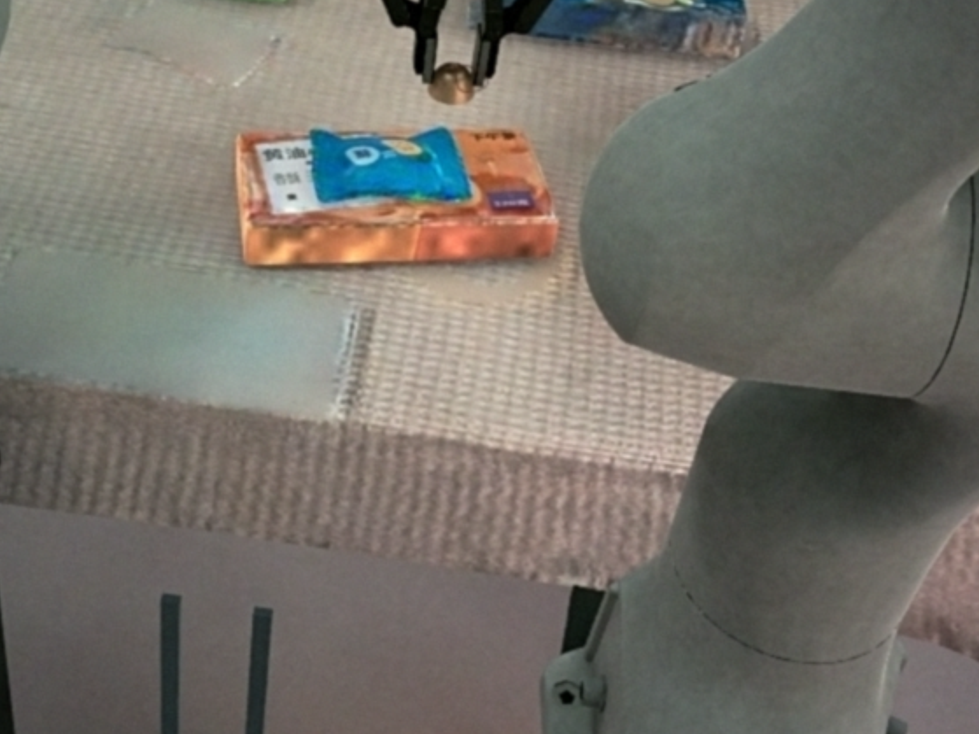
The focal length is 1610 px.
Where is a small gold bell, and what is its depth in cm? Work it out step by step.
Position in the image: (445, 83)
Endpoints: (429, 84), (472, 84)
Span in pixels = 472 - 429 = 43 px
Real span ≈ 2.9 cm
Depth = focal length × real span / span in pixels = 1610 × 2.9 / 43 = 108.6 cm
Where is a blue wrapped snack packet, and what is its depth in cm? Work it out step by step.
Position in the image: (352, 174)
Endpoints: (312, 167), (463, 163)
Span in pixels = √((463 - 312)² + (167 - 163)²) = 151 px
Real span ≈ 10.3 cm
Depth = focal length × real span / span in pixels = 1610 × 10.3 / 151 = 109.8 cm
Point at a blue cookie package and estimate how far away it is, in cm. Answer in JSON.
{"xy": [703, 16], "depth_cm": 126.4}
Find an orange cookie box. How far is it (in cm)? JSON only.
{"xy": [503, 221], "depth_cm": 106.3}
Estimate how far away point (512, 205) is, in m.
1.073
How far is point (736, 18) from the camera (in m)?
1.265
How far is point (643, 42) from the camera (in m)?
1.281
